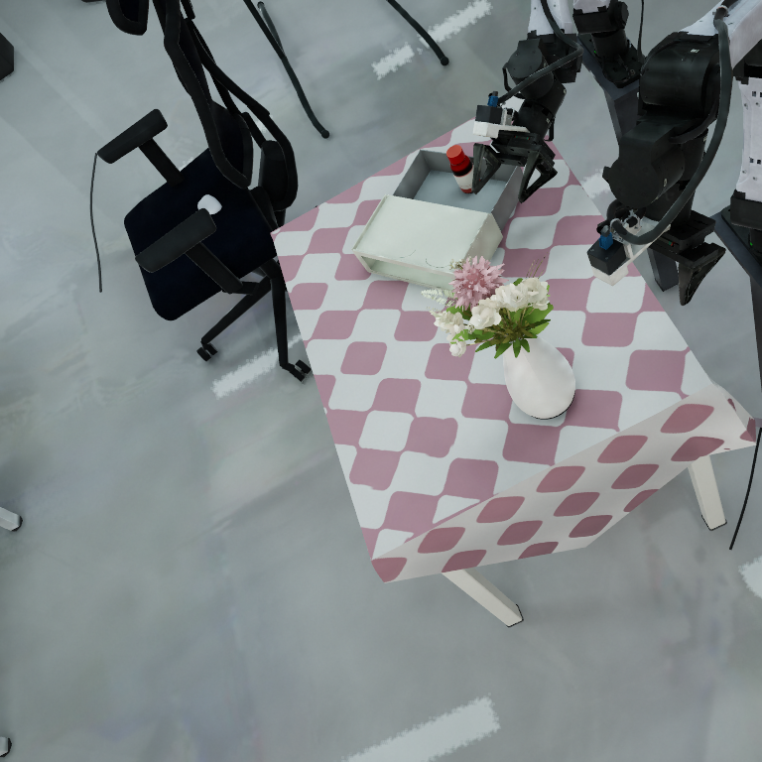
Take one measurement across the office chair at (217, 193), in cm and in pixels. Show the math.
True size: about 56.6 cm
Edge pixels: (125, 227), (296, 165)
Size in the image = sqrt((296 - 125)^2 + (227 - 165)^2) = 182 px
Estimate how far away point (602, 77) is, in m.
1.610
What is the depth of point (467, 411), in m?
1.376
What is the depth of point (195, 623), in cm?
231.6
